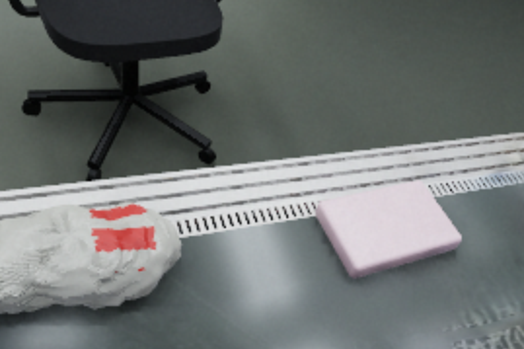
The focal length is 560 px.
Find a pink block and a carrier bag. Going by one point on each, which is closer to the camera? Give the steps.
Pink block: pixel (402, 219), depth ≈ 81.6 cm
Carrier bag: pixel (61, 262), depth ≈ 59.5 cm
Compare the depths: 59.5 < 81.6
Closer to the camera: carrier bag
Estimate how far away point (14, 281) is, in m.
0.574
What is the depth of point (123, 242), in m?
0.621
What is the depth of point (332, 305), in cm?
72.8
